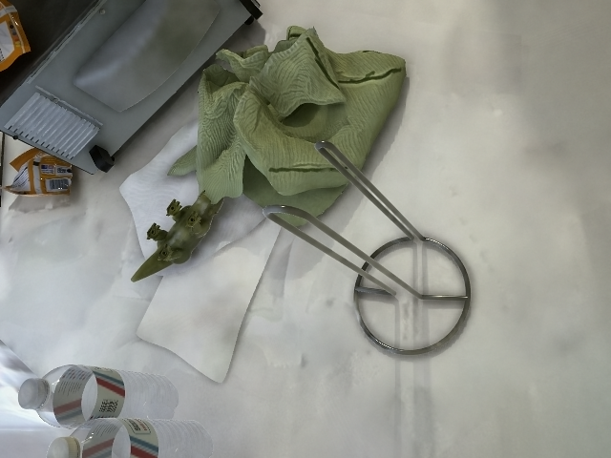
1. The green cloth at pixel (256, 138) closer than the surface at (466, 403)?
No.
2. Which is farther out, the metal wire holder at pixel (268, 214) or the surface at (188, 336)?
The surface at (188, 336).
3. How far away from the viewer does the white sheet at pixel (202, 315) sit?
71.8 centimeters.
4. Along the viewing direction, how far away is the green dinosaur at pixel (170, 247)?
70.8 centimeters.
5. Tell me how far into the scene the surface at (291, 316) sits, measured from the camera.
66.1 centimeters.
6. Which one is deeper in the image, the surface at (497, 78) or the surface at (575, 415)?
The surface at (497, 78).
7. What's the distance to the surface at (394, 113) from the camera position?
68.0 centimeters.
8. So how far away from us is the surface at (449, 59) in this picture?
66.7 centimeters.
